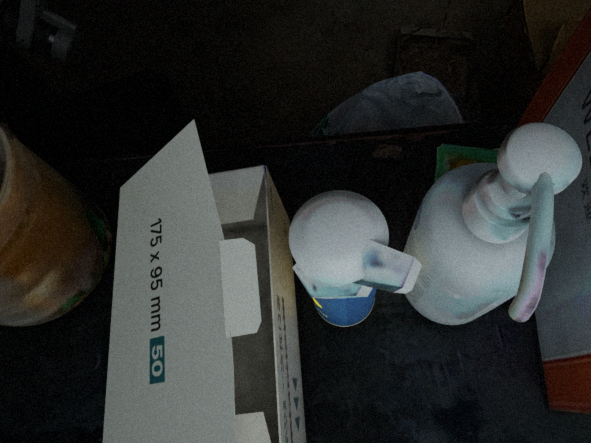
depth at the white plastic bottle at (x=502, y=251) ... 22.0 cm
the blue white spray bottle at (x=325, y=260) depth (from camera) ... 20.9 cm
the spot at pixel (x=68, y=106) range from camera ... 91.2 cm
nearest pick (the spot at pixel (x=209, y=36), the spot at pixel (x=274, y=419)) ... the spot at pixel (x=274, y=419)
lens-to-spot at pixel (x=48, y=32) distance ... 51.7 cm
the spot at pixel (x=197, y=243) z-depth ... 23.5 cm
